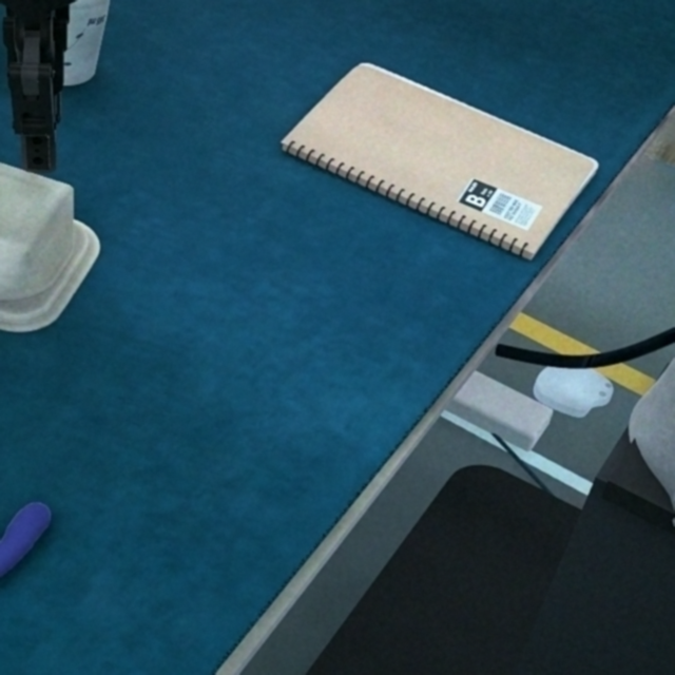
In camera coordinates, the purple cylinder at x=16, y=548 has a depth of ninety-two centimetres.
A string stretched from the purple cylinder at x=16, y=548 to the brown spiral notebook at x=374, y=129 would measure fifty-two centimetres.
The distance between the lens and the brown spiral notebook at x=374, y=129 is one hundred thirty centimetres.
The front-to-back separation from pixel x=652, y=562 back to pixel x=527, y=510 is eighty-one centimetres.
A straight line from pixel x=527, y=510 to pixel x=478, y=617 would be eighteen centimetres long.
